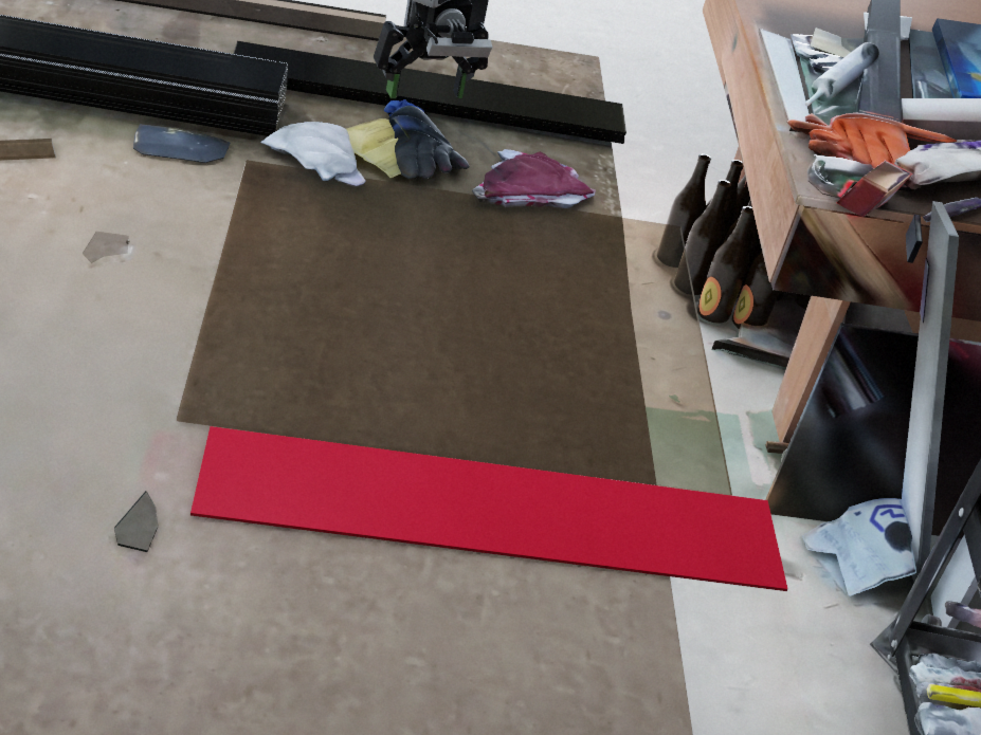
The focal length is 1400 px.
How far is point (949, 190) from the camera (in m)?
2.33
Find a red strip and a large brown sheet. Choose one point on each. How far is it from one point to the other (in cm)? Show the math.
Red strip: at (573, 518), depth: about 142.4 cm
Large brown sheet: at (399, 334), depth: about 161.2 cm
Difference across the image: about 26.1 cm
Depth difference = 161.2 - 142.4 = 18.8 cm
Straight-line distance = sqrt(difference across the image^2 + depth difference^2) = sqrt(26.1^2 + 18.8^2) = 32.2 cm
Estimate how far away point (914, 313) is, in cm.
321.0
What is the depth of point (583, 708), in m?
1.25
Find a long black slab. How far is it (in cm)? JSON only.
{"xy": [218, 74], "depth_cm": 190.2}
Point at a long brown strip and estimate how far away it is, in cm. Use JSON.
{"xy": [284, 8], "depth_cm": 221.4}
